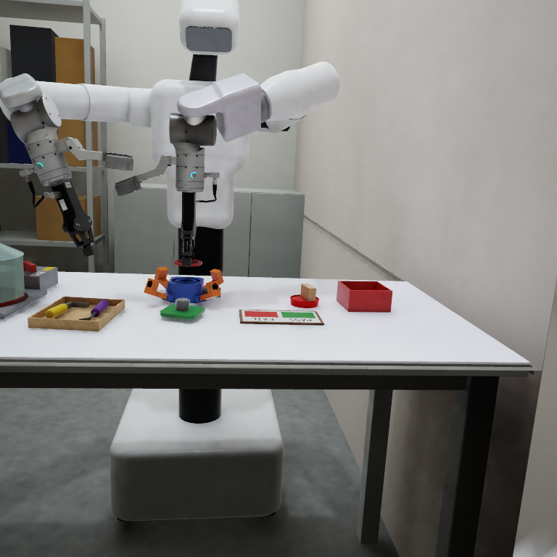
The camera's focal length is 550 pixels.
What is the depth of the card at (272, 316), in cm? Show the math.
Actual span: about 15.6 cm
Edges: (239, 316), (320, 318)
Span in pixels = sqrt((320 - 239)^2 + (318 - 316)^2) = 81 px
Depth = focal length * actual span / span in pixels = 550 * 15.6 / 81 = 105.9 cm
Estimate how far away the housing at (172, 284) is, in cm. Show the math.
Actual span: about 14.3 cm
Edges: (146, 283), (218, 286)
Span in pixels = sqrt((218 - 146)^2 + (286 - 283)^2) = 72 px
Depth = focal length * actual span / span in pixels = 550 * 14.3 / 72 = 109.2 cm
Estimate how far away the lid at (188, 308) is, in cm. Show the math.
Actual span: about 7.2 cm
Edges: (167, 306), (205, 310)
Span in pixels = sqrt((205 - 167)^2 + (310 - 306)^2) = 38 px
Depth = focal length * actual span / span in pixels = 550 * 7.2 / 38 = 104.2 cm
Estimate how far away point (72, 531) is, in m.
1.53
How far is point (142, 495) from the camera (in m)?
1.48
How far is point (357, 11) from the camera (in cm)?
212.6
